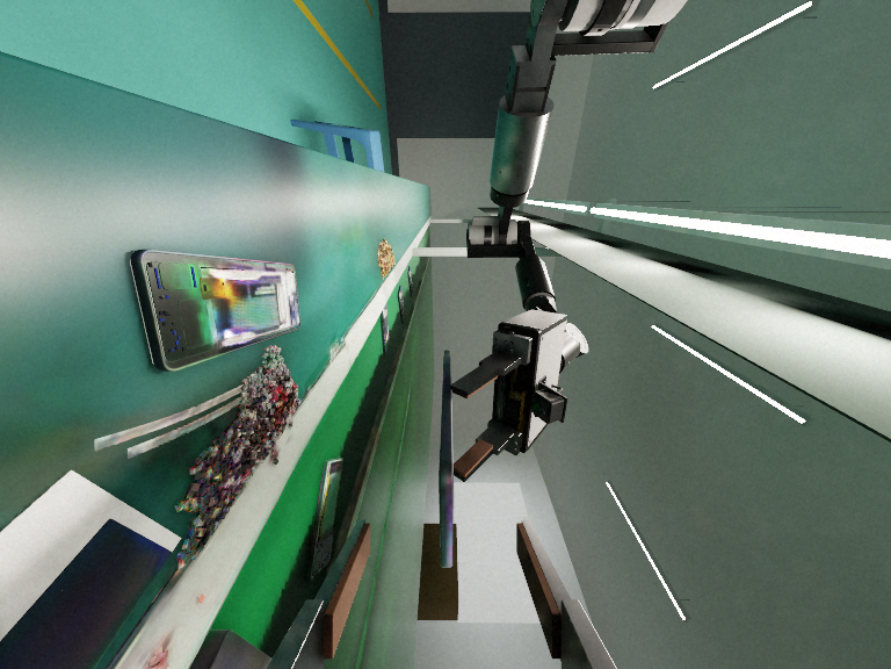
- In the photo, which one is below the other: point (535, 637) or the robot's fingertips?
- Point (535, 637).
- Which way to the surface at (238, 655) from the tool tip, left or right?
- Left.
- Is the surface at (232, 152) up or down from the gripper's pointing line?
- Up.
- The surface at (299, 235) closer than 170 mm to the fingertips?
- No.
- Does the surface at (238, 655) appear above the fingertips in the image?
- No.
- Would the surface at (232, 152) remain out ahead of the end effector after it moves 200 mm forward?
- No.
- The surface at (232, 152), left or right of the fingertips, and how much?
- 189 mm left.
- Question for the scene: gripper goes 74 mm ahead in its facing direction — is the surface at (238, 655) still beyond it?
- Yes.
